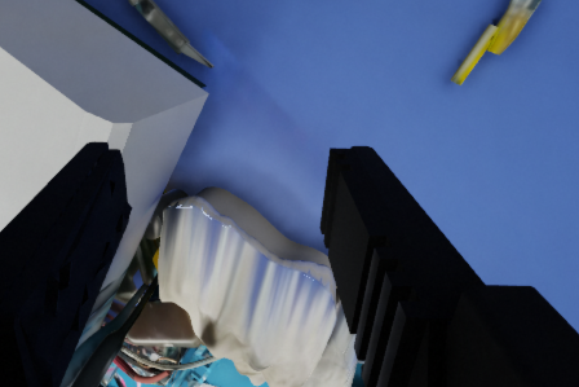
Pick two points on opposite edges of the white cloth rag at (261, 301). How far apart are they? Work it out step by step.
Physical span ≈ 14.0 cm
Opposite edges: (160, 234), (356, 364)
Span in the image = √((356 - 160)² + (364 - 234)²) = 235 px
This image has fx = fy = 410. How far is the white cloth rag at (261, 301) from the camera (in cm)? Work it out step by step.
Depth = focal length · physical span / span in the image = 410 · 14.0 / 235 = 24.4 cm
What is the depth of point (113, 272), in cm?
24.0
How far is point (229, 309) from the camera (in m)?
0.231
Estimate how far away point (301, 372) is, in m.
0.235
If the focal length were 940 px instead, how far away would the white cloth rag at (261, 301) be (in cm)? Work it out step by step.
Depth = focal length · physical span / span in the image = 940 · 14.0 / 235 = 56.0 cm
